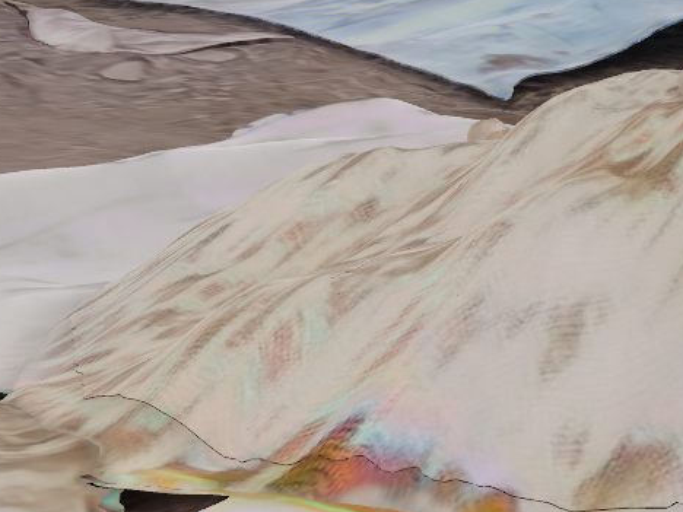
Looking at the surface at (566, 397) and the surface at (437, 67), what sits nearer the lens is the surface at (566, 397).
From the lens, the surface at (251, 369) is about 36.4 inches away.
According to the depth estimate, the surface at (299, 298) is 37.0 inches from the camera.
